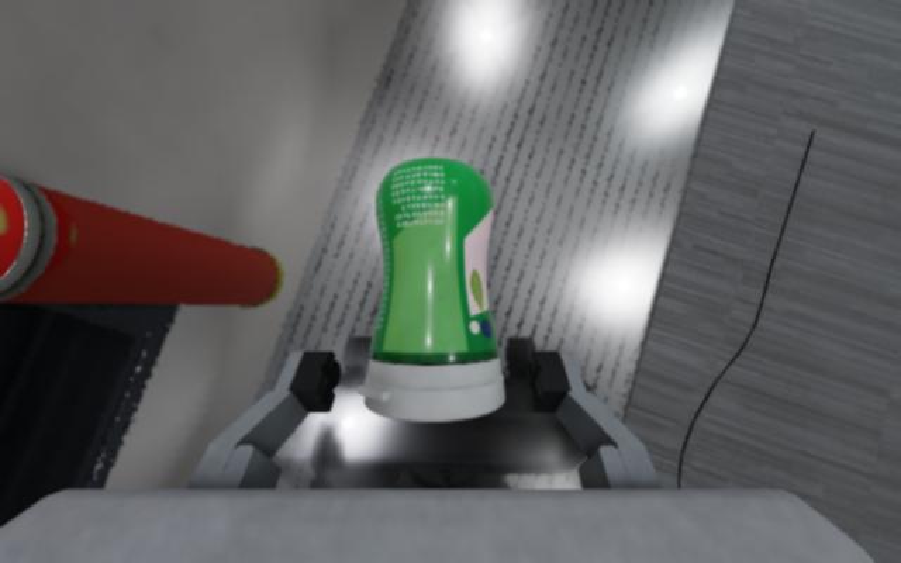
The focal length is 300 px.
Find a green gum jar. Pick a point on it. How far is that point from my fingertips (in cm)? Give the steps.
Where the fingertips would meet: at (432, 357), depth ≈ 12.1 cm
Green gum jar: at (431, 341), depth ≈ 9.5 cm
Forward = object depth − fingertip depth = 9.5 − 12.1 = -2.6 cm
Right of the fingertips ≈ 0.1 cm
Down from the fingertips ≈ -1.1 cm
Total distance = √(forward² + right² + down²) = √((-2.6)² + 0.1² + (-1.1)²) = 2.8 cm
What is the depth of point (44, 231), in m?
0.153
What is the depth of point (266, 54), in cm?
15.9
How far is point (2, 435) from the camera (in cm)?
14.4
